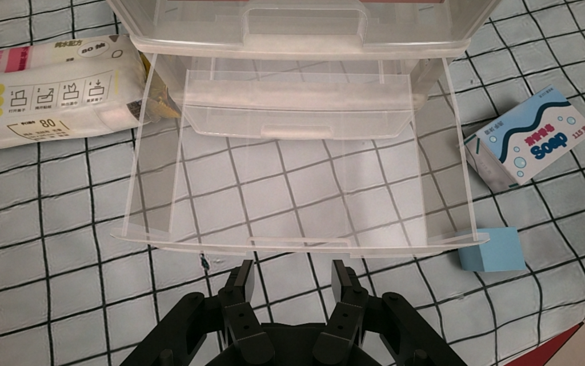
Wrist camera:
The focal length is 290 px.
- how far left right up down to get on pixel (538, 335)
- Right 229mm, then down 91mm.
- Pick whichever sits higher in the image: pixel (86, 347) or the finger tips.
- The finger tips.
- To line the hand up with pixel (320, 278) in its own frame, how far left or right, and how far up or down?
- Right 25mm, then down 37mm.
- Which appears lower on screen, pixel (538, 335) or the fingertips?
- Pixel (538, 335).
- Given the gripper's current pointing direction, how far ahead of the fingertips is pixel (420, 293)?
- Approx. 46mm.
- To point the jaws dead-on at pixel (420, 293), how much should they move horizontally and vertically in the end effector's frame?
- Right 113mm, then down 45mm.
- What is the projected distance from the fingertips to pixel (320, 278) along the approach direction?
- Approx. 58mm.
